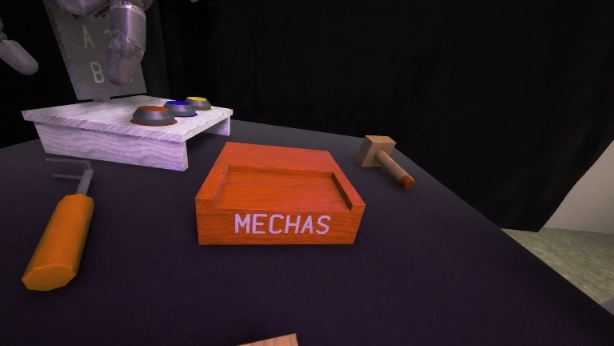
How far is the bench @ (x=69, y=128) from me, looking through this camera?
The camera is 24.4 cm from the bench @ (x=69, y=128).
Which is nearest the camera out of the case @ (x=250, y=189) and the blue tejo @ (x=189, y=110)?
The case is in front.
Measure how far the bench @ (x=69, y=128) and the blue tejo @ (x=189, y=110) are from each other.
Close to 12.9 cm.
delta depth the tamper @ (x=373, y=150) vs point (x=476, y=239)?
Looks like 12.7 cm.
How far would I have to move to get from point (x=73, y=268) to point (x=81, y=212) in a straight line?
Straight line: 5.3 cm.
